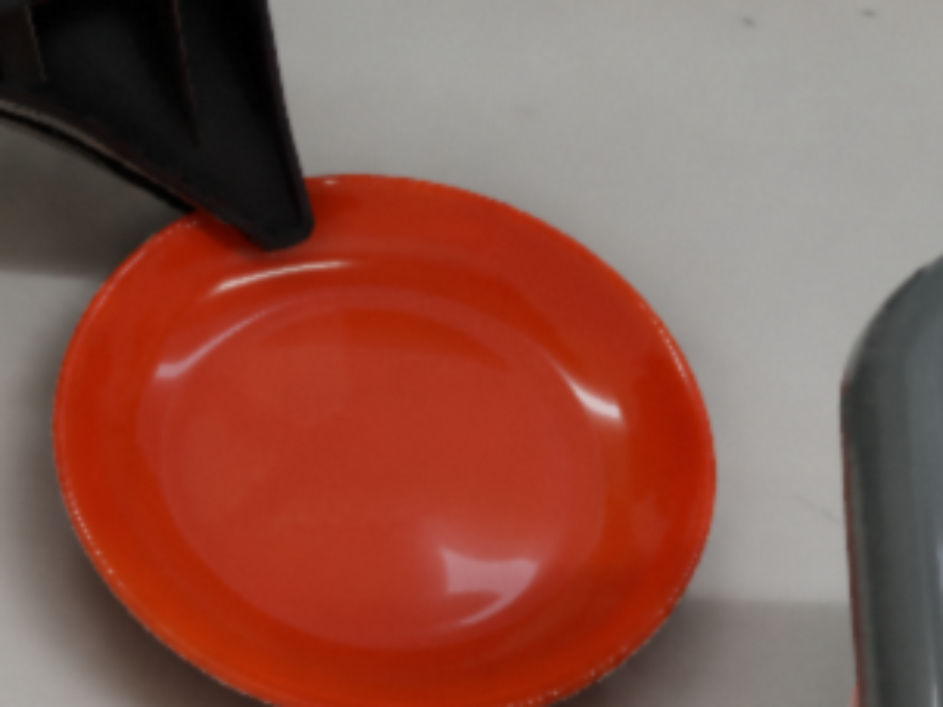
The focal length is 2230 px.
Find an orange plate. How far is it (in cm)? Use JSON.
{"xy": [446, 446], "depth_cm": 52.9}
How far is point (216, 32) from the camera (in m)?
0.532
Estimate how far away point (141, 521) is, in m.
0.500
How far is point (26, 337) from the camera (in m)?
0.542
